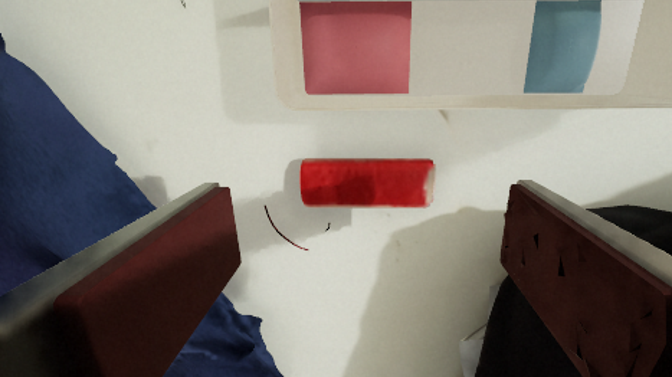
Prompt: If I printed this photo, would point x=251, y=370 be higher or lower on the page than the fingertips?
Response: lower

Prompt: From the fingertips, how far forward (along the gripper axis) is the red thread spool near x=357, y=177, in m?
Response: 0.041 m

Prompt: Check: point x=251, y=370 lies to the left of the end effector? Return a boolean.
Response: true

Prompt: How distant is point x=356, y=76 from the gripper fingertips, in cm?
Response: 5.4 cm

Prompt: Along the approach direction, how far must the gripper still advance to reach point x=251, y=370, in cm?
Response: 4.2 cm

